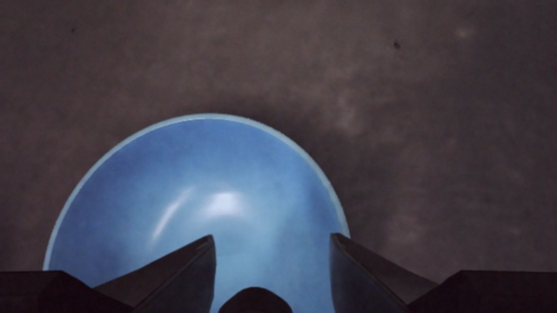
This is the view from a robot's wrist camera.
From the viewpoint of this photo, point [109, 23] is 302 mm away.
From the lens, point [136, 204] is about 225 mm away.
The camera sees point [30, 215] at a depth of 261 mm.
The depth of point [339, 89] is 253 mm.
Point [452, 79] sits 243 mm from the camera.
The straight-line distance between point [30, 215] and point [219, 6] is 179 mm.
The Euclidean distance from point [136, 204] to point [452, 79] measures 187 mm.
